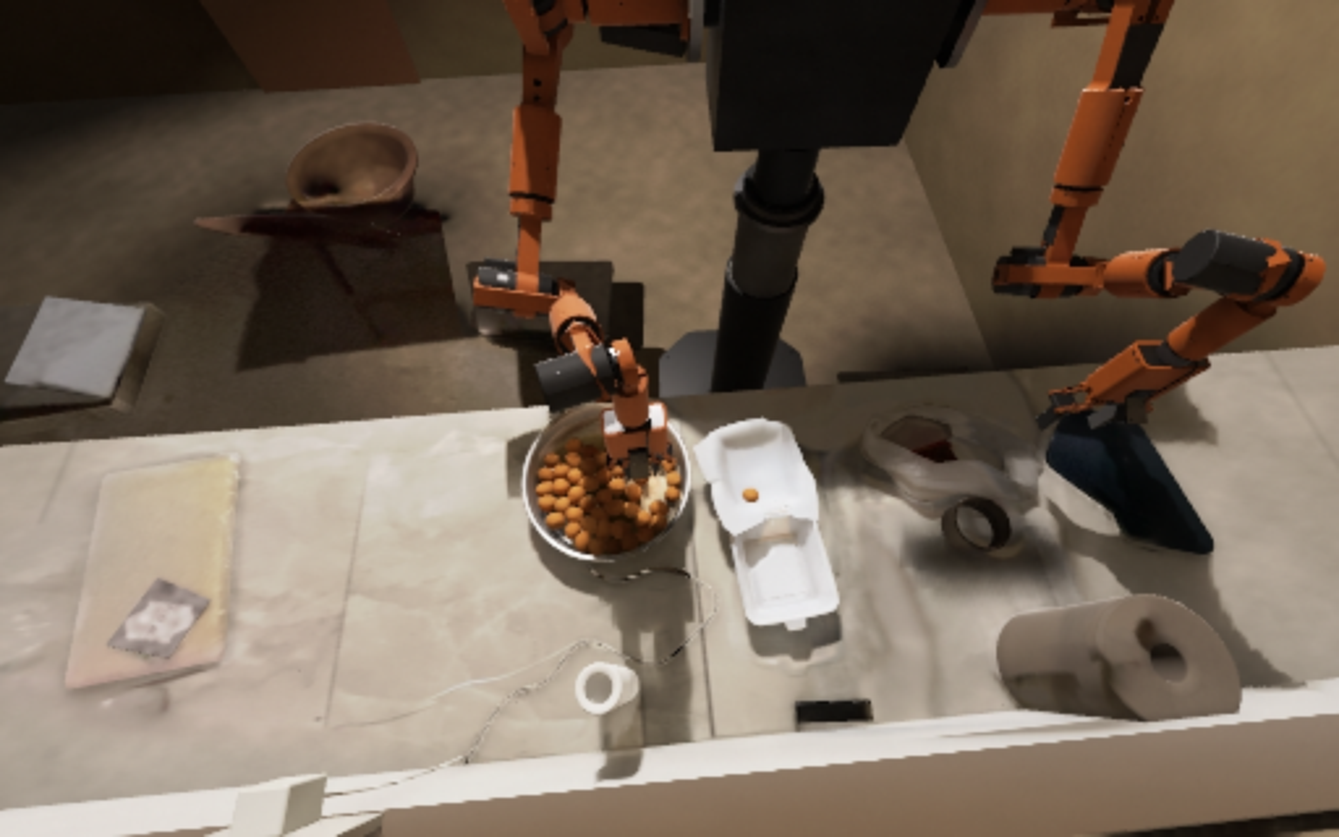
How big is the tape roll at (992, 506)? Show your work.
Actual size ≈ 9.7 cm
Edges: (946, 540), (1003, 512)
Size in the image = √((1003 - 946)² + (540 - 512)²) = 64 px
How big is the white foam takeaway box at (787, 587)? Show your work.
Actual size ≈ 17.2 cm
Edges: (766, 513), (799, 630)
Size in the image = √((799 - 766)² + (630 - 513)²) = 122 px
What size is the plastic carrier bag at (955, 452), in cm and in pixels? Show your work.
Actual size ≈ 28.8 cm
Edges: (861, 452), (1038, 452)
Size in the image = 1038 - 861 = 177 px
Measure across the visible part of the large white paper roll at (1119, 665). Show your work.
Actual size ≈ 13.0 cm
Edges: (1119, 596), (1119, 719)
Size in the image = 719 - 596 = 123 px
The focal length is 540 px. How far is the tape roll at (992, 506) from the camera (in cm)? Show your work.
Depth = focal length × actual size / size in the image = 540 × 9.7 / 64 = 81.8 cm
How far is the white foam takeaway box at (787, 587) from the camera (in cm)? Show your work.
Depth = focal length × actual size / size in the image = 540 × 17.2 / 122 = 76.1 cm
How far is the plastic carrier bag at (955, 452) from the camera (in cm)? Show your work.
Depth = focal length × actual size / size in the image = 540 × 28.8 / 177 = 87.9 cm
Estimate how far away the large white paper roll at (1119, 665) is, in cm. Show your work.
Depth = focal length × actual size / size in the image = 540 × 13.0 / 123 = 57.1 cm
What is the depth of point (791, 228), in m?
0.95
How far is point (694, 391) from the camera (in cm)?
170.9
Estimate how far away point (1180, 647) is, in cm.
59.6
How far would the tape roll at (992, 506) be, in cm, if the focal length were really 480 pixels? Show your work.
Depth = focal length × actual size / size in the image = 480 × 9.7 / 64 = 72.8 cm
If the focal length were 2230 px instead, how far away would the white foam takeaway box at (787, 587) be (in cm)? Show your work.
Depth = focal length × actual size / size in the image = 2230 × 17.2 / 122 = 314.4 cm
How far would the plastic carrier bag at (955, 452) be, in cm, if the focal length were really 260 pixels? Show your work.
Depth = focal length × actual size / size in the image = 260 × 28.8 / 177 = 42.3 cm
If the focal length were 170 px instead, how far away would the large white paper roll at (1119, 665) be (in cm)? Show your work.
Depth = focal length × actual size / size in the image = 170 × 13.0 / 123 = 18.0 cm
